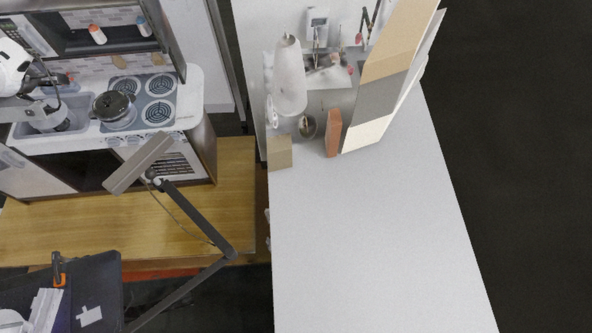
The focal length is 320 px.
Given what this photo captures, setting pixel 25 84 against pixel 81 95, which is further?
pixel 81 95

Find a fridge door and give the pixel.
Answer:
(35, 179)

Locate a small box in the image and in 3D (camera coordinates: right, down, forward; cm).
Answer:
(280, 155), at (-3.7, -2.6, 76.8)

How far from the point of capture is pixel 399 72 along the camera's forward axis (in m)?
0.64

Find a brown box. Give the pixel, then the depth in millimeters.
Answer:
[332,146], 796 millimeters

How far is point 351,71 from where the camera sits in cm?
77.7

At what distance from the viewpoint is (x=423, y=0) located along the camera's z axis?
25.55 inches

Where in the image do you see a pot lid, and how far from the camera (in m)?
(116,105), 1.073 m

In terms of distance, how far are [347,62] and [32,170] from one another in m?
1.27

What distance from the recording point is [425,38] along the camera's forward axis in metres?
0.67

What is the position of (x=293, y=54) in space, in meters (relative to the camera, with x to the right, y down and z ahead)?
(-0.006, -0.262, 0.760)

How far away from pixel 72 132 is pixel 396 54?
1089 millimetres

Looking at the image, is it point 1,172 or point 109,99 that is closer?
point 109,99

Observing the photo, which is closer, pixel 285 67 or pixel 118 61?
pixel 285 67

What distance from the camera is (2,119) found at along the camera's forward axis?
29.65 inches

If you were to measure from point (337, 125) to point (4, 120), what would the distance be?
30.39 inches

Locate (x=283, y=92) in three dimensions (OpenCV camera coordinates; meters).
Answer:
(-0.033, -0.188, 0.831)

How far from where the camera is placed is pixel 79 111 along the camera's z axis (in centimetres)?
124.1

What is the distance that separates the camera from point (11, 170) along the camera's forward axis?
125.9cm

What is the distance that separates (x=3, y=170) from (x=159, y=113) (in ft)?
2.25

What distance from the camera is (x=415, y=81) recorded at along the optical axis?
0.91 meters
